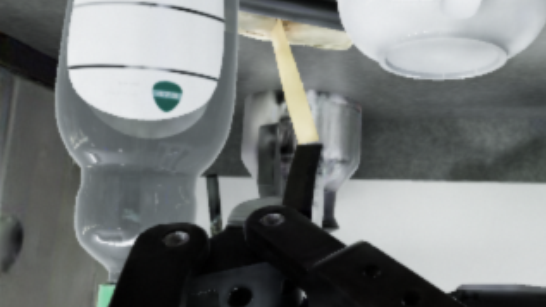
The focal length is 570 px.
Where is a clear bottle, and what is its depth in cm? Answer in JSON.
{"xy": [183, 56], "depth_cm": 28.7}
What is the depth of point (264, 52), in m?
0.58
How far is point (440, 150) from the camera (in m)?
0.83
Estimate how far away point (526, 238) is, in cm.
80.9
